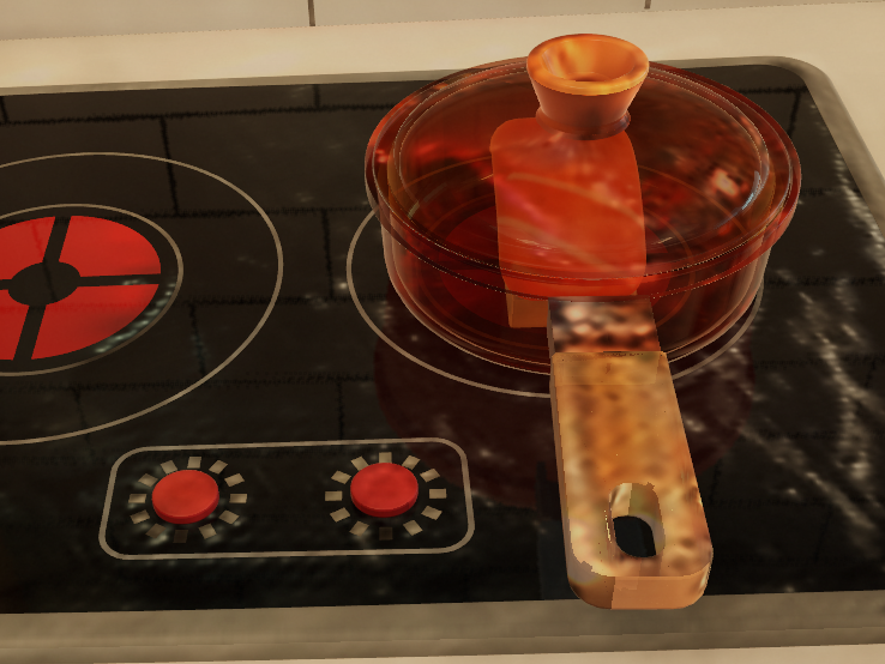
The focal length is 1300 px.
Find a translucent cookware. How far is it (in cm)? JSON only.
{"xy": [600, 173], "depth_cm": 24.3}
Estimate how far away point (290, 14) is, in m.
0.386
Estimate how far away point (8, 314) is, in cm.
28.5
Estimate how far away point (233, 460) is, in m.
0.248
